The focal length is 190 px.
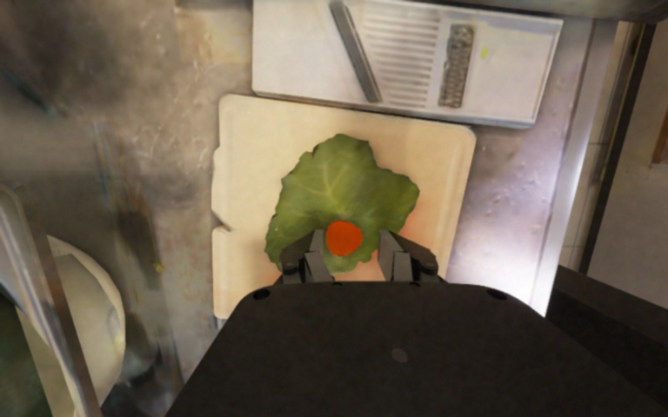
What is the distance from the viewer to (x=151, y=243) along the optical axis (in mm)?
181

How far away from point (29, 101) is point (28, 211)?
0.146 metres

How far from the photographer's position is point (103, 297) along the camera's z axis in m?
0.154

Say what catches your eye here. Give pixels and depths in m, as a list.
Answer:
- white cutting board [255, 139]: 0.156 m
- white mandoline slicer [301, 40]: 0.140 m
- carrot slice [341, 232]: 0.163 m

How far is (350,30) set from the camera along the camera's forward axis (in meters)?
0.138

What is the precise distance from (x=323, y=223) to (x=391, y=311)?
0.120m

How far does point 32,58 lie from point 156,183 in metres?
0.126

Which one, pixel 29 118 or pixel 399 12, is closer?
pixel 399 12

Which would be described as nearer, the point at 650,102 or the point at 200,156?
the point at 200,156

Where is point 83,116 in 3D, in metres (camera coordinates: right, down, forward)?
(-0.207, -0.076, 0.160)

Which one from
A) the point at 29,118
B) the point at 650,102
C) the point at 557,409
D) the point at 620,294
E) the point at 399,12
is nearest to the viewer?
the point at 557,409

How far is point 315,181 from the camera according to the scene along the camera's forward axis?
15.9cm

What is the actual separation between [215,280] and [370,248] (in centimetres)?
14.5

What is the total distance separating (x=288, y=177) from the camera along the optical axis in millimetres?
157

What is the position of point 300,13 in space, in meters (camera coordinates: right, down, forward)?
(-0.024, -0.138, 0.137)

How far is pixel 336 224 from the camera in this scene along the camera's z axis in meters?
0.162

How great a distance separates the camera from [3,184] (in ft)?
0.303

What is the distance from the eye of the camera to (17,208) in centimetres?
9.5
